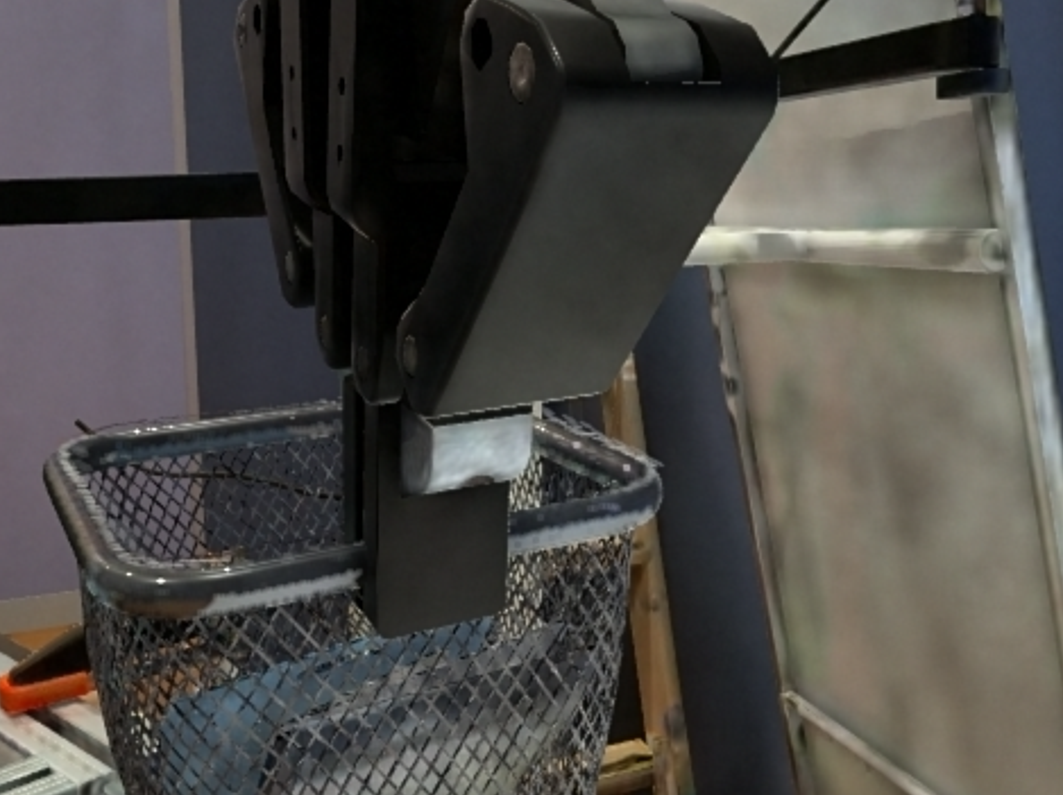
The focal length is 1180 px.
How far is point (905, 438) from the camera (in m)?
0.783
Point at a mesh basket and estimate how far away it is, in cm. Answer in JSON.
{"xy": [118, 565], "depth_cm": 17.2}
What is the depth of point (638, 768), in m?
1.521
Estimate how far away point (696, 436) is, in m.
1.601
